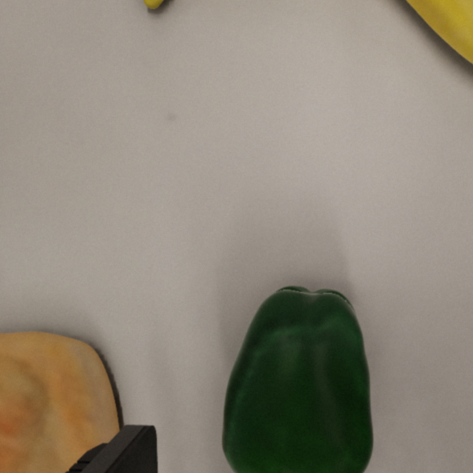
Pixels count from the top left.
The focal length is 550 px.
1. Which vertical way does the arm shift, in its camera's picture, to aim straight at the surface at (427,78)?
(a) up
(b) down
(a)
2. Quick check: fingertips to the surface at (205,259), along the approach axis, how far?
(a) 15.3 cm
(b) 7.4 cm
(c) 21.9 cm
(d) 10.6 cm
(a)
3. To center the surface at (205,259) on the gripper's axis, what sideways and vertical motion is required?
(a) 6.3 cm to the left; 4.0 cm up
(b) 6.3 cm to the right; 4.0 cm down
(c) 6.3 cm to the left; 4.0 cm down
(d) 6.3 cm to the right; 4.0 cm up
(a)
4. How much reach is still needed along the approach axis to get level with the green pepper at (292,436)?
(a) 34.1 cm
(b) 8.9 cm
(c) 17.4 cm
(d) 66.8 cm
(b)
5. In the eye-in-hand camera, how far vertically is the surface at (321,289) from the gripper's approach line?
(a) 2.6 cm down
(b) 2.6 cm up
(b)
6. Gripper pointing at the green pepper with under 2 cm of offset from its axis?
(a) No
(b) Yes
(a)
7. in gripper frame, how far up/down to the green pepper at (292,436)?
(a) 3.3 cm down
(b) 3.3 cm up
(a)
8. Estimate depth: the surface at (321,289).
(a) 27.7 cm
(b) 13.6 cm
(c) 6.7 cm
(a)
